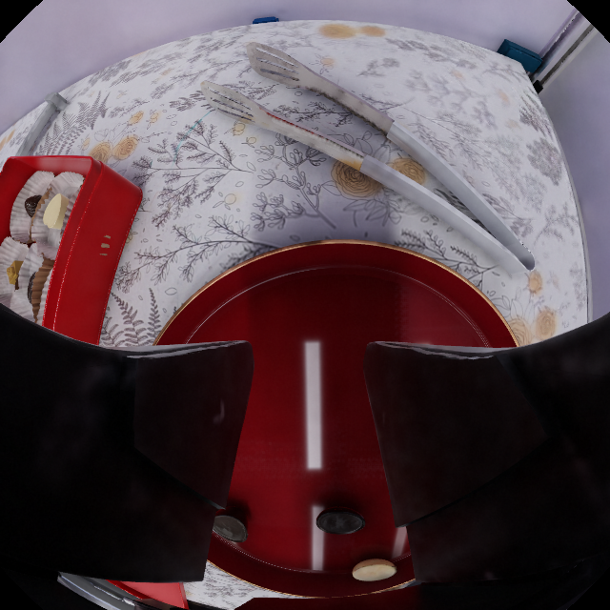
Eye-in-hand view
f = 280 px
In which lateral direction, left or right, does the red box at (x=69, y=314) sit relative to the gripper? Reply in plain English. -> The red box at (x=69, y=314) lies to the gripper's left.
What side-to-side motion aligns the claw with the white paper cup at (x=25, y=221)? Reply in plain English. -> Seen from the wrist camera, the white paper cup at (x=25, y=221) is offset from the fingertips by 33.2 cm left.
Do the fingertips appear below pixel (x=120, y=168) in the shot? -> Yes.
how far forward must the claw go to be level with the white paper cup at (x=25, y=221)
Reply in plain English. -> Moving straight along its axis, the tool tip reaches the level of the white paper cup at (x=25, y=221) after 14.7 cm.
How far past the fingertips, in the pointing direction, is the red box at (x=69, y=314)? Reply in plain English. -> The forward distance from the fingertips along the tool axis to the red box at (x=69, y=314) is 4.8 cm.
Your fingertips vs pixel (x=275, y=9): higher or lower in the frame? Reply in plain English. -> The fingertips are lower in the frame.
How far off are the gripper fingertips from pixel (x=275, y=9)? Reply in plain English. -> Measured at the fingertips, my distance to pixel (x=275, y=9) is 37.2 cm.
